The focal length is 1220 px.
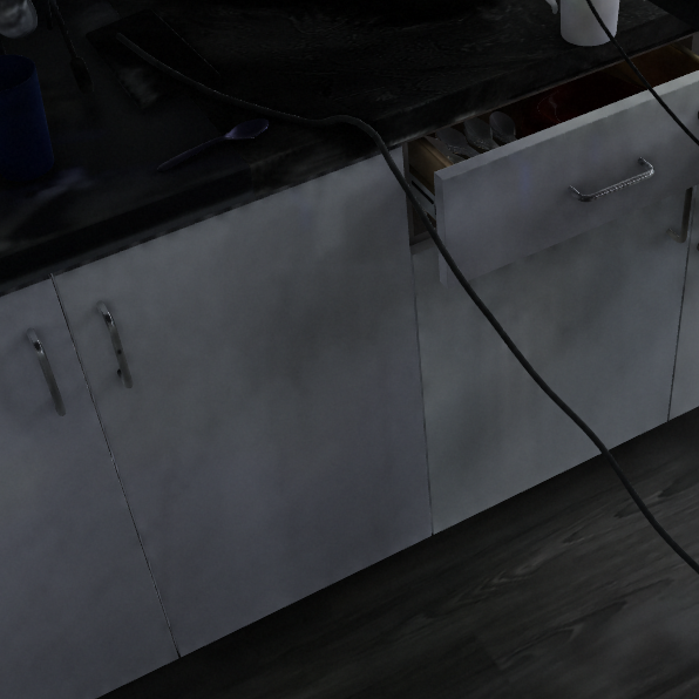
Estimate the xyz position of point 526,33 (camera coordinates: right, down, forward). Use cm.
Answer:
(21.1, -37.8, 145.0)

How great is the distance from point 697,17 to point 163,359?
74.3 cm

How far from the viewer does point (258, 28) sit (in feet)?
4.987

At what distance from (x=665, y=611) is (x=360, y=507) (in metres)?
0.506

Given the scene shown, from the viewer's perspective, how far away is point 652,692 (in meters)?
1.754

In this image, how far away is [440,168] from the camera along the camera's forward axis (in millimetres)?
1401

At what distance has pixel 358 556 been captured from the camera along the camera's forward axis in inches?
71.45

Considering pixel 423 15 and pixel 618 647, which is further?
pixel 618 647

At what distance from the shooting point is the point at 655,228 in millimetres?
1691

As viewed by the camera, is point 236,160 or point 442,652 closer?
point 236,160

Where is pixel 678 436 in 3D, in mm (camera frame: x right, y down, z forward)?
(569, 151, 2103)

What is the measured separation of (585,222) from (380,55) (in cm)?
32.0

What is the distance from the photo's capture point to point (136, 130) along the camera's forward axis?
4.499 feet

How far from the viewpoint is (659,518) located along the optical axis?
1979 mm

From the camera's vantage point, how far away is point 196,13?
156.5cm

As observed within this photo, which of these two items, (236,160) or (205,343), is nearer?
(236,160)

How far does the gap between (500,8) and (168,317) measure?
562 mm
